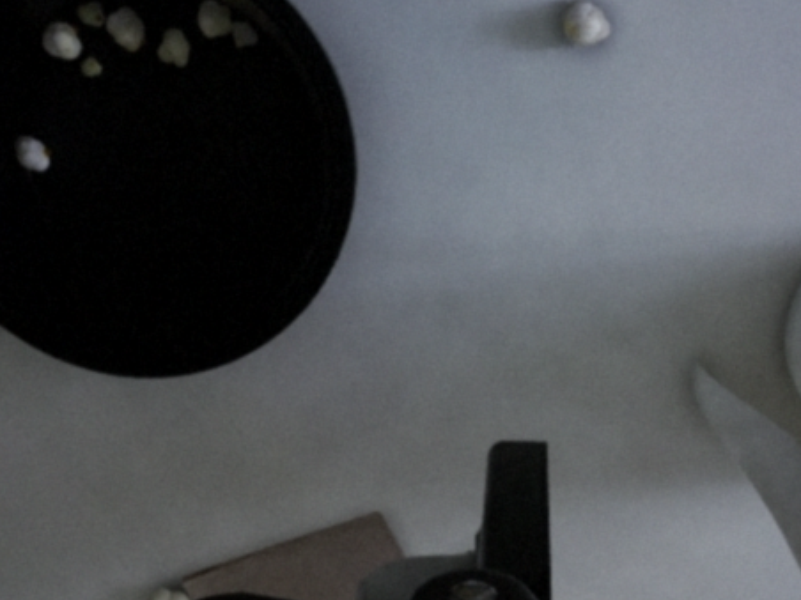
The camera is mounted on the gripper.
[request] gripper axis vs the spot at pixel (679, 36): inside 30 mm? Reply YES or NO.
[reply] NO
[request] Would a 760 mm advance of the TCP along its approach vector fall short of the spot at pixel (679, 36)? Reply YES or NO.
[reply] NO
